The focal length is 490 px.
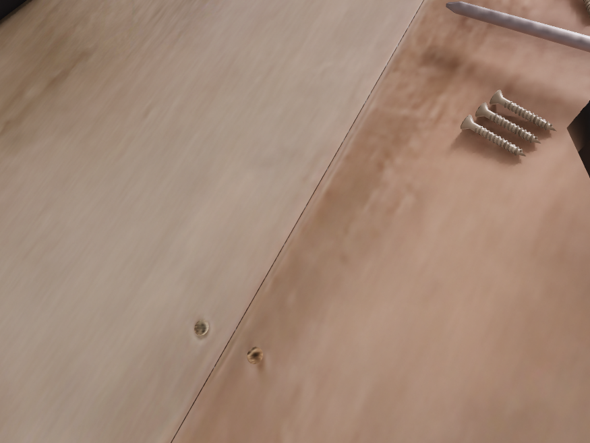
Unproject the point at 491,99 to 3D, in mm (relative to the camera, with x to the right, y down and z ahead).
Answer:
(86, -54, 220)

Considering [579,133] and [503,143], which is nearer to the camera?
[579,133]

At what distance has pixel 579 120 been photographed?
0.12 m

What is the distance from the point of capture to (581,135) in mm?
119

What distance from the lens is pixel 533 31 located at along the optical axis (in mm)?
221

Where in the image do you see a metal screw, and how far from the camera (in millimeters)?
(465, 124), 218 millimeters

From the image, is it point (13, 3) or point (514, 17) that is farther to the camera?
point (13, 3)

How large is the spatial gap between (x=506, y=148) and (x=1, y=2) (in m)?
0.41

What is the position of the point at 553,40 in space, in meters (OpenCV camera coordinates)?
(0.112, -0.078, 0.217)

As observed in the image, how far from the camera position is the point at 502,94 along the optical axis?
0.724 feet

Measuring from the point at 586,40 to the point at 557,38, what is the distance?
0.01m

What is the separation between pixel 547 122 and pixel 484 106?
0.085 feet

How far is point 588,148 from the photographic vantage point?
11.8 cm

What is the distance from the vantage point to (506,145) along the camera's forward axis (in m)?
0.21

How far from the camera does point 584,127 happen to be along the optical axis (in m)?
0.12

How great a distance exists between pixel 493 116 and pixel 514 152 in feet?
0.07

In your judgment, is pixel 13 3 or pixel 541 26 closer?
pixel 541 26

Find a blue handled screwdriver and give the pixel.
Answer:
(578, 40)

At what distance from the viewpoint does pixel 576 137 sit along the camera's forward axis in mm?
122
